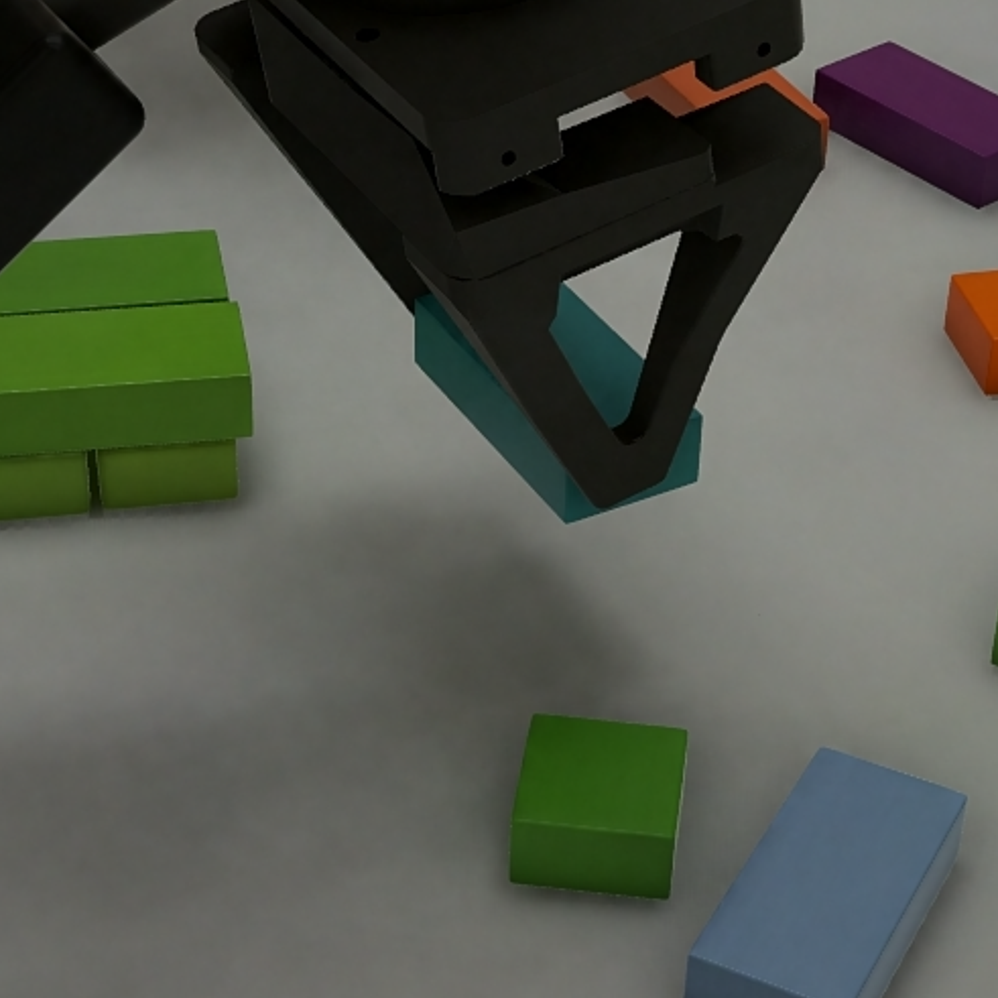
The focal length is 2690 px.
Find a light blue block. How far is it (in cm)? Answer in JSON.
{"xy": [787, 966], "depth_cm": 42.6}
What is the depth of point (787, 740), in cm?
49.3
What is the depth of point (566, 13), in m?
0.407
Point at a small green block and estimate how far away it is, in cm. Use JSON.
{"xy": [602, 836], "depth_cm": 45.1}
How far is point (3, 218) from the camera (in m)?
0.392
